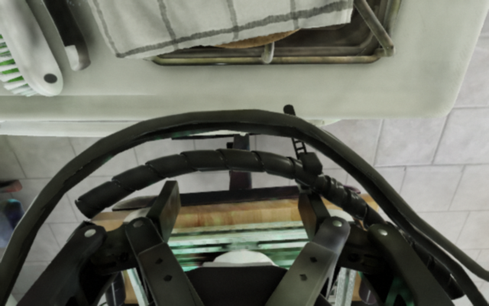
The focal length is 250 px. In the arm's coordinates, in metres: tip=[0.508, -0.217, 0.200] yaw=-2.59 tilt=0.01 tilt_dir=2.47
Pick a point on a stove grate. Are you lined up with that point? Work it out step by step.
Stove grate: pixel (370, 19)
Going straight down, the gripper lands at: (241, 119)
Error right in the picture ≈ 0.096 m
Error up in the picture ≈ 0.101 m
Picture right, in the arm's axes = (cos(yaw), sin(yaw)) = (cos(-2.59), sin(-2.59)) = (-0.852, -0.524)
Picture up, in the arm's axes = (-sin(yaw), cos(yaw)) = (0.524, -0.852)
Move = error right × picture right + error up × picture up = 0.096 × (-0.852, -0.524) + 0.101 × (0.524, -0.852) = (-0.029, -0.136) m
Target = tip + move = (0.508, -0.217) + (-0.029, -0.136) = (0.479, -0.353) m
Distance to move = √((-0.029)² + (-0.136)²) = 0.139 m
Lined up (within 0.02 m)? 0.139 ≥ 0.02, so no
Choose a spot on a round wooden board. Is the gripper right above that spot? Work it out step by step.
Round wooden board: pixel (276, 36)
Going straight down, the gripper lands at: (241, 119)
Error right in the picture ≈ 0.026 m
Error up in the picture ≈ 0.090 m
Picture right, in the arm's axes = (cos(yaw), sin(yaw)) = (cos(-2.59), sin(-2.59)) = (-0.852, -0.524)
Picture up, in the arm's axes = (-sin(yaw), cos(yaw)) = (0.524, -0.852)
Move = error right × picture right + error up × picture up = 0.026 × (-0.852, -0.524) + 0.090 × (0.524, -0.852) = (0.025, -0.090) m
Target = tip + move = (0.508, -0.217) + (0.025, -0.090) = (0.533, -0.307) m
Distance to move = √(0.025² + (-0.090)²) = 0.093 m
Lined up (within 0.02 m)? 0.093 ≥ 0.02, so no
